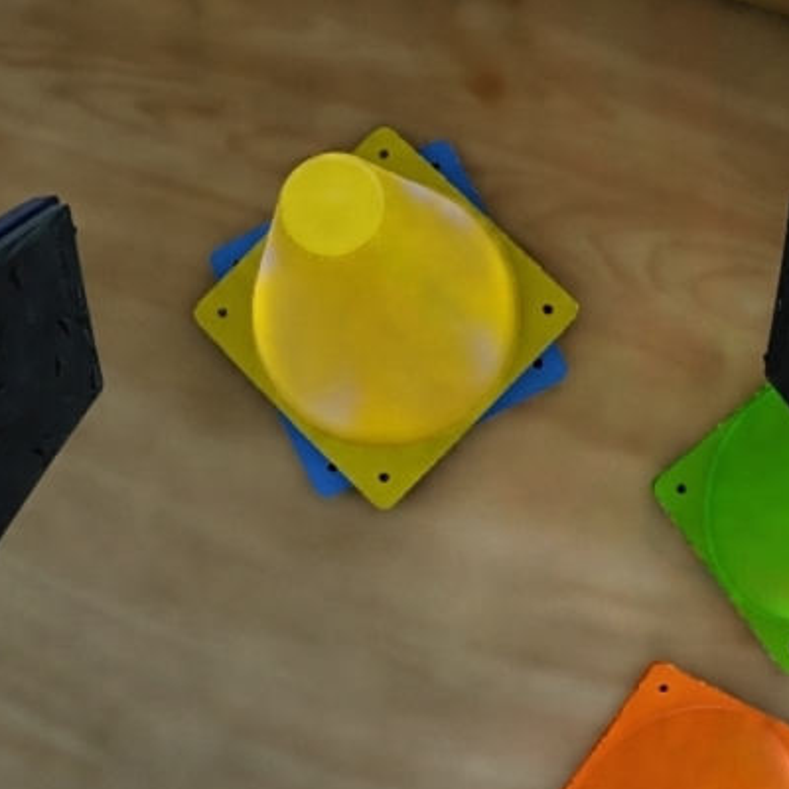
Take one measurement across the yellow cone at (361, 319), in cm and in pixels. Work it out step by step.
Actual size ≈ 12.7 cm
Endpoints: (278, 406), (473, 204)
Apparent size = sqrt((473 - 278)^2 + (406 - 204)^2) = 281 px
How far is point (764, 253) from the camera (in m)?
0.363
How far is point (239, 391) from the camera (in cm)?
35.0
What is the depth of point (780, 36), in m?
0.382
